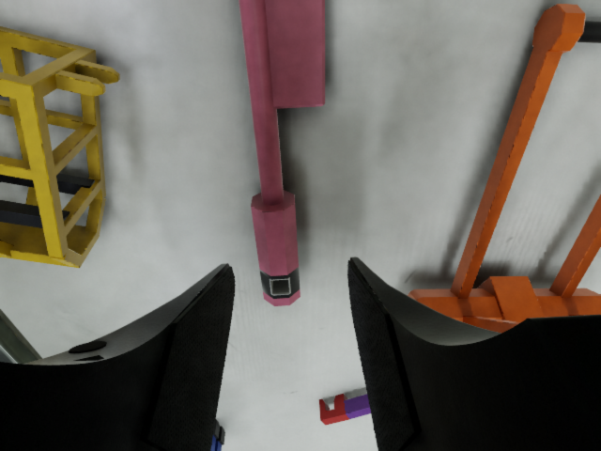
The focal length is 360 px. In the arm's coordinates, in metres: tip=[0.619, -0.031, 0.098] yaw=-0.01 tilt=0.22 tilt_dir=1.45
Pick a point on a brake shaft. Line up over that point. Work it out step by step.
Brake shaft: at (294, 81)
Where the gripper would land: (286, 217)
Error right in the picture ~ 0.008 m
Error up in the picture ~ 0.056 m
Picture right, in the arm's axes = (cos(yaw), sin(yaw)) = (cos(-0.01), sin(-0.01)) = (1.000, -0.010)
Picture up, in the arm's axes = (-sin(yaw), cos(yaw)) = (0.010, 1.000)
Move = error right * picture right + error up * picture up = 0.008 * (1.000, -0.010) + 0.056 * (0.010, 1.000) = (0.009, 0.056) m
New position = tip + move = (0.619, -0.031) + (0.009, 0.056) = (0.628, 0.025) m
Length of the move = sqrt(0.009**2 + 0.056**2) = 0.057 m
Lined up before moving (within 0.02 m)? 0.057 >= 0.02, so no
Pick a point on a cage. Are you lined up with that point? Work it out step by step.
Cage: at (30, 241)
Where the gripper would land: (286, 217)
Error right in the picture ~ -0.109 m
Error up in the picture ~ 0.003 m
Picture right, in the arm's axes = (cos(yaw), sin(yaw)) = (cos(-0.01), sin(-0.01)) = (1.000, -0.010)
Picture up, in the arm's axes = (-sin(yaw), cos(yaw)) = (0.010, 1.000)
Move = error right * picture right + error up * picture up = -0.109 * (1.000, -0.010) + 0.003 * (0.010, 1.000) = (-0.109, 0.004) m
New position = tip + move = (0.619, -0.031) + (-0.109, 0.004) = (0.510, -0.027) m
Length of the move = sqrt((-0.109)**2 + 0.004**2) = 0.109 m
Lined up (within 0.02 m)? 0.109 >= 0.02, so no
